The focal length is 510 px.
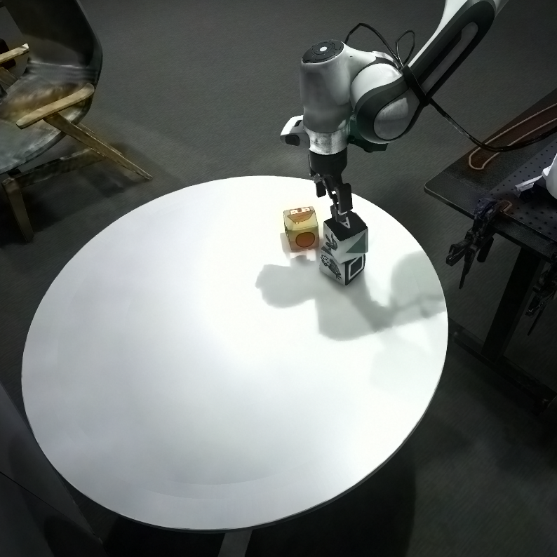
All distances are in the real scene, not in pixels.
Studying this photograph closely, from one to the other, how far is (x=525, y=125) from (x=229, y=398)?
3.851 feet

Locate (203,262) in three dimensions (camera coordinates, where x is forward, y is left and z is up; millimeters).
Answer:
(1327, 195, 40)

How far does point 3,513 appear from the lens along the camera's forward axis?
1008 millimetres

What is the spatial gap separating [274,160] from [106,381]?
6.374 ft

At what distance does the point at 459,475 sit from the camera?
160.4 centimetres

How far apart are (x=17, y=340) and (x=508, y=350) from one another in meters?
2.004

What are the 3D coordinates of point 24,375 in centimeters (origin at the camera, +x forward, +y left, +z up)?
(115.9, 57.3, -22.1)

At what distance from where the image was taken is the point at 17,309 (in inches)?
90.37

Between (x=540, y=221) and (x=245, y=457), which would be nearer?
(x=245, y=457)

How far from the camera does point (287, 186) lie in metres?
1.489

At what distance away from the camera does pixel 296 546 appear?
1522 mm

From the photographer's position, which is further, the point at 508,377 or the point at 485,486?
the point at 508,377

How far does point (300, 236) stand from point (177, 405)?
50.7 centimetres

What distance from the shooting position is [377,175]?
2644mm

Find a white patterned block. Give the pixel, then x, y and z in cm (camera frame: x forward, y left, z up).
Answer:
[349, 271], at (119.6, -17.0, 1.5)

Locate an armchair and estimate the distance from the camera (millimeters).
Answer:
(52, 16), 2365 millimeters

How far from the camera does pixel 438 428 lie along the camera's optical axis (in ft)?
5.628

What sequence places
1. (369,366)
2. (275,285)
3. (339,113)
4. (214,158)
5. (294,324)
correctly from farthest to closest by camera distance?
(214,158) → (275,285) → (294,324) → (369,366) → (339,113)

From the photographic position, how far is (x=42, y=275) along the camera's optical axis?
7.944 ft
